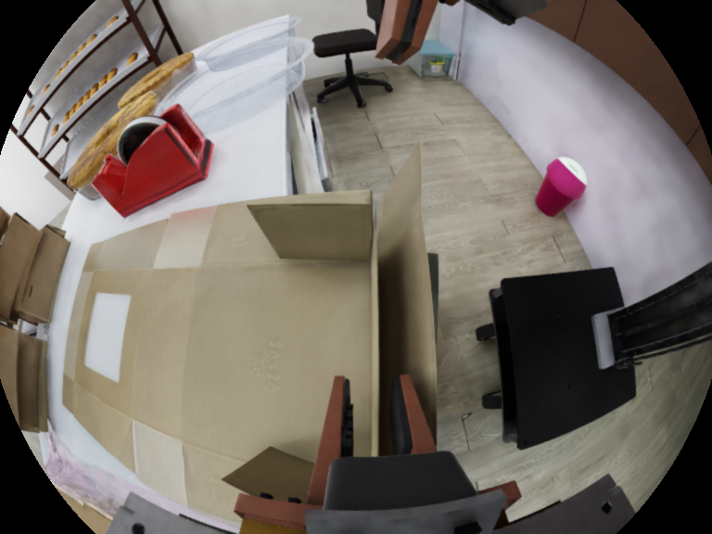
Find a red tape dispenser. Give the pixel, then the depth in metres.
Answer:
(161, 151), 0.209 metres

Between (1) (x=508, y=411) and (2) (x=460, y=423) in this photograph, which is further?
(2) (x=460, y=423)

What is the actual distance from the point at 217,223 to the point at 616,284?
1.09 meters

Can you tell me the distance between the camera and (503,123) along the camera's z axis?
140.9 centimetres

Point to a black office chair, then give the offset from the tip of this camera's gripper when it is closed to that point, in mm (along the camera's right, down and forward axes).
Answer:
[321,44], offset (-230, -1484, 1099)

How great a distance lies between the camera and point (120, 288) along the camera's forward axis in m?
0.21

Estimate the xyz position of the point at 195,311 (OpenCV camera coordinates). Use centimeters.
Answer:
(-14.2, 4.0, 19.4)

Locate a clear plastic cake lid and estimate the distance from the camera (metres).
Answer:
(267, 76), 0.373 metres

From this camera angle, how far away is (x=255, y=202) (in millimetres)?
235

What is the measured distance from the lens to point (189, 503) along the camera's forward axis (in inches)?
4.77

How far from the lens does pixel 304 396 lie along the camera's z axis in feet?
0.53

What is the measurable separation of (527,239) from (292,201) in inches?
48.73

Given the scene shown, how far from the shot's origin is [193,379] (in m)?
0.17

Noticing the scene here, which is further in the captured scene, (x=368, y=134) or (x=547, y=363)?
(x=368, y=134)

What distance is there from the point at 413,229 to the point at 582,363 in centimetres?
76.1

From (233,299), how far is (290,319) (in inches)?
2.18

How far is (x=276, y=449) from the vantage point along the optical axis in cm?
14.2

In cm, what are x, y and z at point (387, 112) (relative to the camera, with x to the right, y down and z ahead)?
(21.3, -106.1, 154.1)

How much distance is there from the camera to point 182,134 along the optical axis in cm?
24.3

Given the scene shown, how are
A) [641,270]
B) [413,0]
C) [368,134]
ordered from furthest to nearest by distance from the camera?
1. [368,134]
2. [641,270]
3. [413,0]
